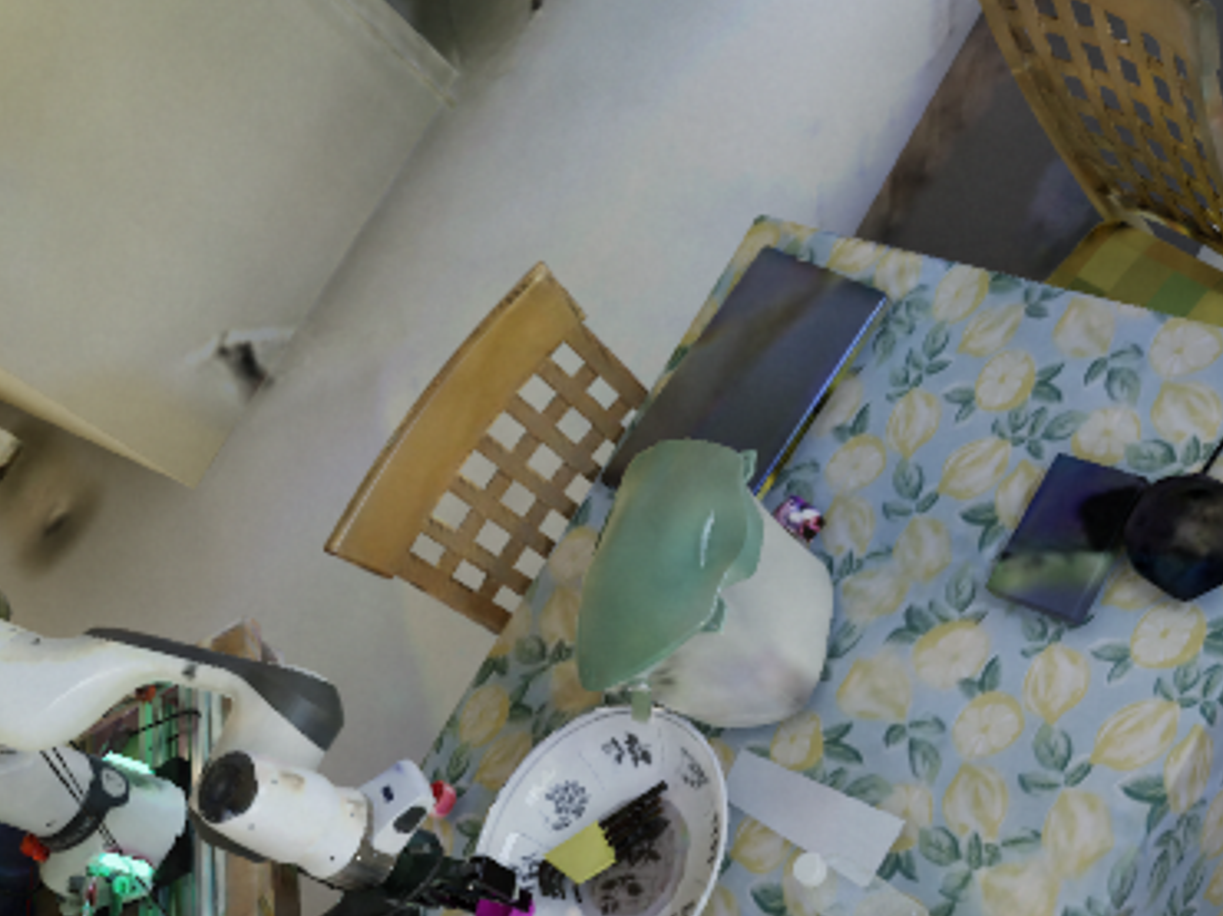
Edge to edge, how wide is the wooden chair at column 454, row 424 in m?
0.23 m.
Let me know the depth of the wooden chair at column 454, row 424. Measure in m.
2.24 m.
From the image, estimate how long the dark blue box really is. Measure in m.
0.17 m.
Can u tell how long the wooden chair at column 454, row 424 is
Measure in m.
0.39 m.
